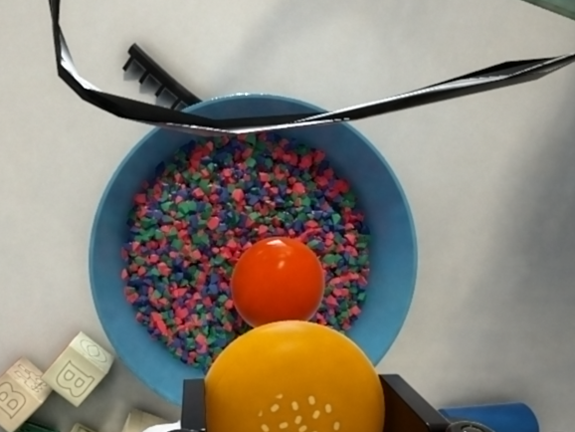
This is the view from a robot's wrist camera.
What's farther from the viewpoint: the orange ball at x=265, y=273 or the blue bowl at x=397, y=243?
the blue bowl

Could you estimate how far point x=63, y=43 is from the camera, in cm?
approximately 17 centimetres

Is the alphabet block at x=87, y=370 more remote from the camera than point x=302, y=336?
yes

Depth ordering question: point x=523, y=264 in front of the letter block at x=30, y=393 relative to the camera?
no

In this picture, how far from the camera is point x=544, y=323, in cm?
approximately 36 centimetres

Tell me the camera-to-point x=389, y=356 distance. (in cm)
approximately 34 centimetres

